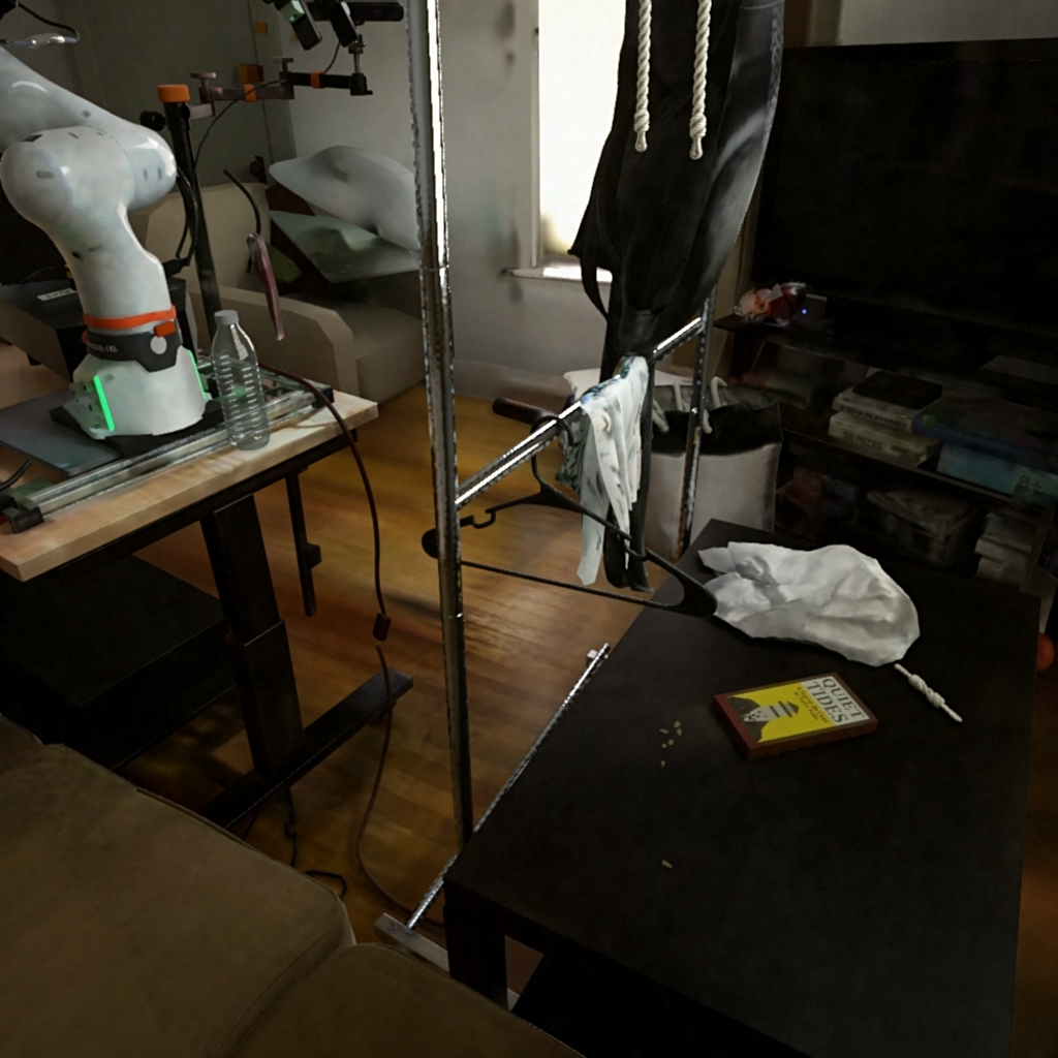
Prompt: How wide is the clear plastic bottle at pixel (226, 348) from the gripper's point of view, in cm?
Response: Around 5.9 cm

Prompt: Please estimate the real-world length of the clear plastic bottle at pixel (226, 348), taking its longest visible dimension. Measure in cm.
Response: Around 18.3 cm

Prompt: Work out how far the black hanger at pixel (699, 601) is from the yellow book at pixel (780, 729). Measure in cm.
Response: Around 25.0 cm

Prompt: Need the closer of the clear plastic bottle at pixel (226, 348) and the black hanger at pixel (699, 601) to the camera.
Response: The black hanger

